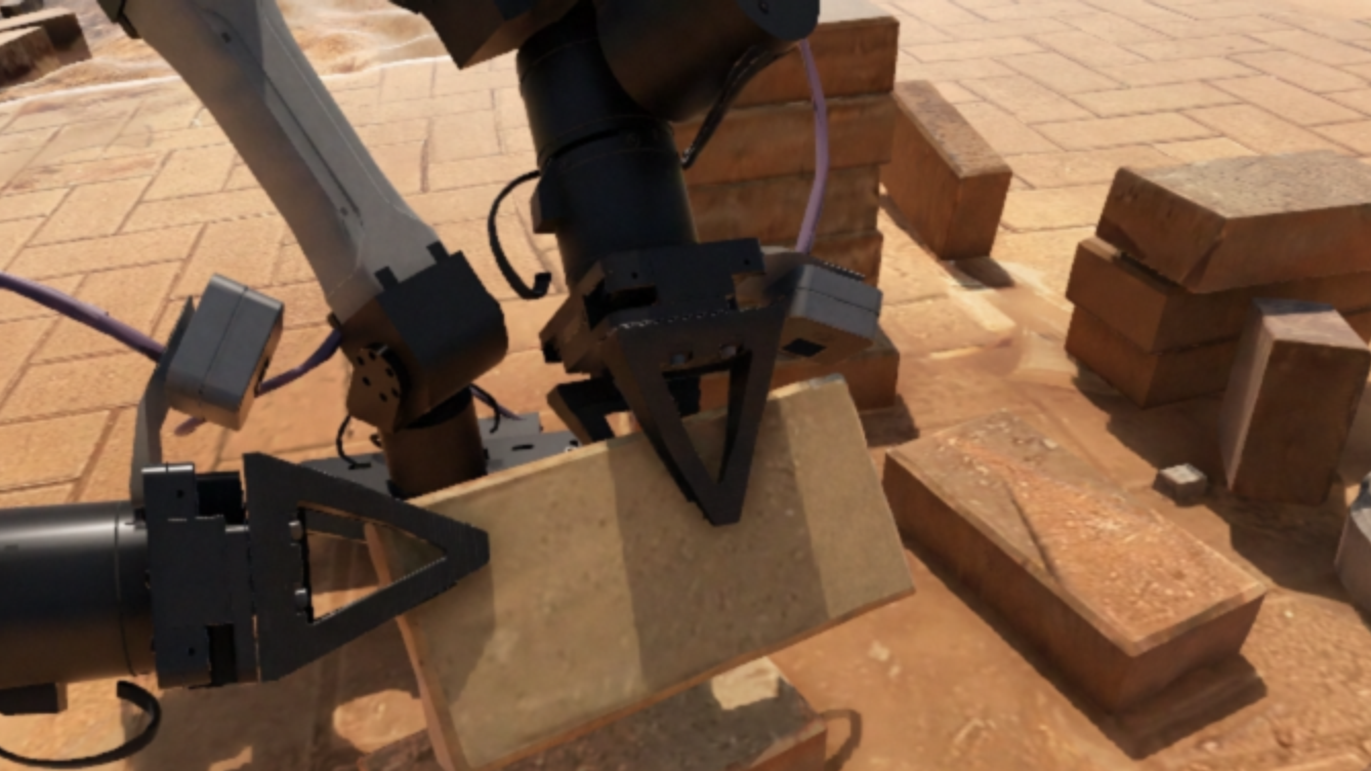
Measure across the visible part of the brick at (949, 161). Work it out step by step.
Physical size ≈ 10.9 cm
Edges: (899, 208), (979, 133)
Size in pixels = √((979 − 899)² + (208 − 133)²) = 110 px
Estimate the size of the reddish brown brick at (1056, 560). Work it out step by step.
Physical size ≈ 21.1 cm
Edges: (891, 447), (1209, 666)
Size in pixels = √((1209 − 891)² + (666 − 447)²) = 386 px
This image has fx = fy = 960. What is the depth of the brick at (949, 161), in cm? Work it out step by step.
Depth = focal length × physical size / size in pixels = 960 × 10.9 / 110 = 95.1 cm
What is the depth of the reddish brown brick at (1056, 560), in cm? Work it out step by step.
Depth = focal length × physical size / size in pixels = 960 × 21.1 / 386 = 52.5 cm
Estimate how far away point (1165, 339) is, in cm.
66.7
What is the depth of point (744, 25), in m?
0.32
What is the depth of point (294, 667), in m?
0.28
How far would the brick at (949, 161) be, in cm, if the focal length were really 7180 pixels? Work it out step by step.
Depth = focal length × physical size / size in pixels = 7180 × 10.9 / 110 = 711.5 cm
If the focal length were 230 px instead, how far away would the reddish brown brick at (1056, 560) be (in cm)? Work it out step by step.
Depth = focal length × physical size / size in pixels = 230 × 21.1 / 386 = 12.6 cm
